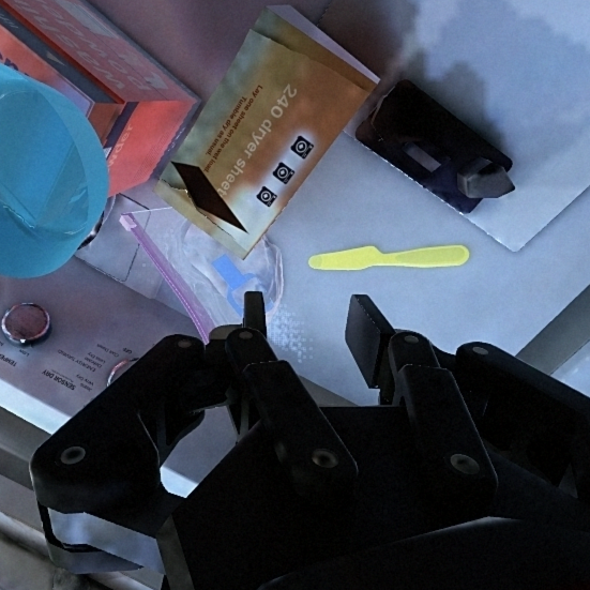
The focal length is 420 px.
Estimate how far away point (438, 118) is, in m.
0.385
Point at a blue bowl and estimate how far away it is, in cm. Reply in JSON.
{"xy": [28, 152], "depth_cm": 27.1}
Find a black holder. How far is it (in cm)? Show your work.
Pixel: (459, 175)
Edges: (377, 105), (497, 198)
Apparent size = sqrt((497 - 377)^2 + (198 - 105)^2) = 152 px
True size: about 13.5 cm
Distance from the camera = focal length * true size / apparent size = 420 * 13.5 / 152 = 37.3 cm
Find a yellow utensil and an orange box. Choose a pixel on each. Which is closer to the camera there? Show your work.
Yellow utensil: at (335, 260), depth: about 48.3 cm
Orange box: at (267, 80), depth: about 30.6 cm
Comparison: 30.6 < 48.3
Closer: orange box
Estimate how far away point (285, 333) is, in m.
0.544
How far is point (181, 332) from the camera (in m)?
0.547
